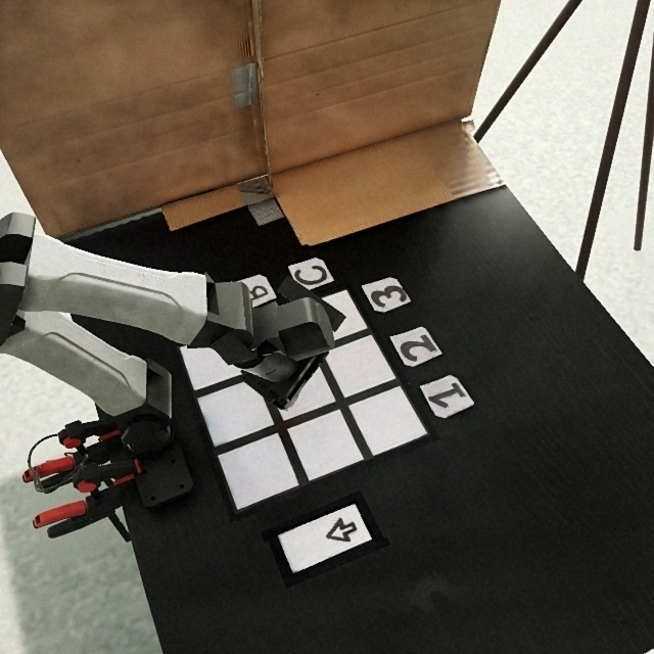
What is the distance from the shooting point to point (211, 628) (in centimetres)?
88.0

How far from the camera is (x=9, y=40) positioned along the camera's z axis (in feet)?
3.024

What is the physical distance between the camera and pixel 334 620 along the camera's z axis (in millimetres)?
883

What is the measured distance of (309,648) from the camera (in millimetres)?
865

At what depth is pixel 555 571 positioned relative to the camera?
35.87 inches

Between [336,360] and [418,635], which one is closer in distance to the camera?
[418,635]

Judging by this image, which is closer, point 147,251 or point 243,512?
point 243,512

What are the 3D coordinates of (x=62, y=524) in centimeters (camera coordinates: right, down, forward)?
(-37.8, 28.3, 102.2)

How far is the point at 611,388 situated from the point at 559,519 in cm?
22.9

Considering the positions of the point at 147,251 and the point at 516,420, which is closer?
the point at 516,420

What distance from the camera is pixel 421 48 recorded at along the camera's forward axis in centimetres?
122.4

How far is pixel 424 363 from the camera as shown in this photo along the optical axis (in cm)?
109.4

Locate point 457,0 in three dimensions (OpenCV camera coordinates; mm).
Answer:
(214, -536, 1173)

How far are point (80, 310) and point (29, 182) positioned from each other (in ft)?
1.635

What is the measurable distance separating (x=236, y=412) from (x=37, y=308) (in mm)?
410

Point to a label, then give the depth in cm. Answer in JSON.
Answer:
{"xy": [414, 348], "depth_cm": 110.8}

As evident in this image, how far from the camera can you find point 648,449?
3.297 feet

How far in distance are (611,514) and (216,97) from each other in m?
0.847
